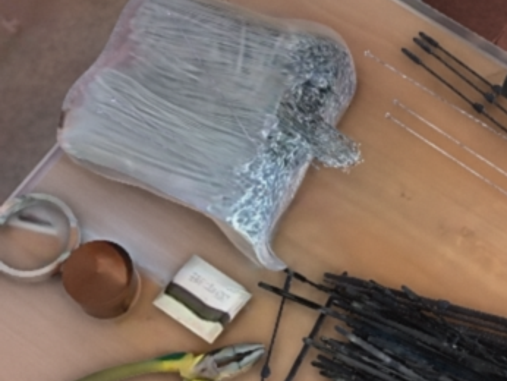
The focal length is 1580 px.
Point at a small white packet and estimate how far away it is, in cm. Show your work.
Location: (213, 302)
Edges: (173, 278), (232, 319)
Apparent span = sqrt((232 - 173)**2 + (319 - 278)**2) = 72 px
True span ~ 6.3 cm
Distance from the camera = focal length * true span / apparent span = 1580 * 6.3 / 72 = 138.2 cm
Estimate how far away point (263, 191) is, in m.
1.275
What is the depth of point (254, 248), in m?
1.272
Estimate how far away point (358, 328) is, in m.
1.301
